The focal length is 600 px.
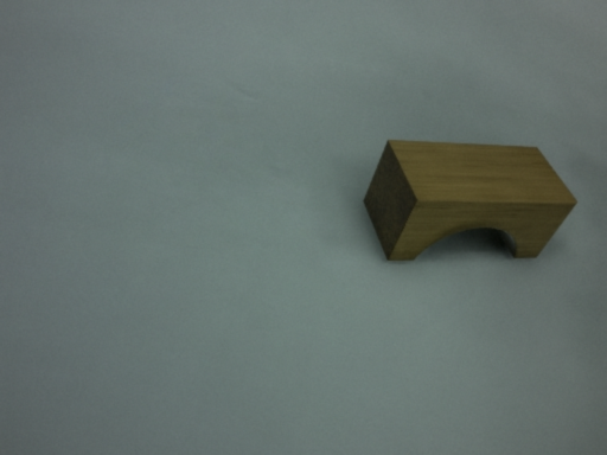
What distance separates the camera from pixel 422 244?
0.634ft

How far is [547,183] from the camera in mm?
199

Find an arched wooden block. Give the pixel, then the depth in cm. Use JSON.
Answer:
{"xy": [494, 184], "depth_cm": 19.2}

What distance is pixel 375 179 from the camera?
205 millimetres

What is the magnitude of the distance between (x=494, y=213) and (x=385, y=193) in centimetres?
3.5

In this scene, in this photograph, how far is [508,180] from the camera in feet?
0.640

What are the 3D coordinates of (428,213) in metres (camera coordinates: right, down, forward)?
(0.038, -0.004, 0.183)

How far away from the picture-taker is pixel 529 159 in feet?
0.679

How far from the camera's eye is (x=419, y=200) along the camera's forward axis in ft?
0.583

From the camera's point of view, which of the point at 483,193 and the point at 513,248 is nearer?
the point at 483,193

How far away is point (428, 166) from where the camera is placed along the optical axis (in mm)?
190

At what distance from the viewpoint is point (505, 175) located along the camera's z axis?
0.197 meters

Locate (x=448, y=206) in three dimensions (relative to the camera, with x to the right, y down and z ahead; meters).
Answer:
(0.044, -0.006, 0.182)

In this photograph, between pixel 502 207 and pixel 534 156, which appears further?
pixel 534 156

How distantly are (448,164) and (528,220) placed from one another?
3.2 cm

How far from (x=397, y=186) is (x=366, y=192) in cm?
2.3

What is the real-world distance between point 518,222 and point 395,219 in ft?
0.135
